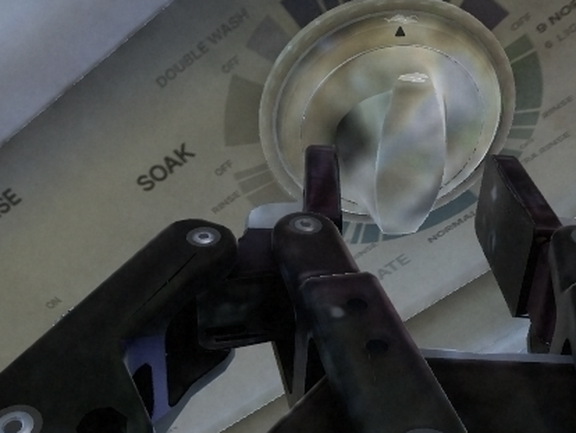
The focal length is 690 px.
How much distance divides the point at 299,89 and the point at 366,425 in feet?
0.391

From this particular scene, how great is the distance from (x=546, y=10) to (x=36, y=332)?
187mm

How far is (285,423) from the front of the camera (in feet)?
0.294

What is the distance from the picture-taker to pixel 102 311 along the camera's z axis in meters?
0.102

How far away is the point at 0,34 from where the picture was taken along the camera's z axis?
0.185 metres

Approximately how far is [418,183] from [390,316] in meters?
0.086

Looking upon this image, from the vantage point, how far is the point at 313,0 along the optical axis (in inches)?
6.99

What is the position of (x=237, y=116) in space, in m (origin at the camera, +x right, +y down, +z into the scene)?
(-0.014, -0.028, 0.195)

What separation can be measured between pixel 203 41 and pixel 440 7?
2.49 inches

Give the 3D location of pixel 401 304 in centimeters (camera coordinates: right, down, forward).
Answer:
(4.1, 3.1, 25.7)

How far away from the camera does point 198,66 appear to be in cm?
18.7

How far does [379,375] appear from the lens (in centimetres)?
8.8

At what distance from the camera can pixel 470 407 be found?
0.306ft

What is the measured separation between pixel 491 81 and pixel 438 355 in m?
0.109

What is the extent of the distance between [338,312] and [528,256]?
0.058m

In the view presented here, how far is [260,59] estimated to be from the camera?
186mm

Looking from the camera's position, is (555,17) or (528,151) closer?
(555,17)

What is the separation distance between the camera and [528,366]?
0.101 metres

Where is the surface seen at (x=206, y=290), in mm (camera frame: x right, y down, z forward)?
(-14, 12, 120)
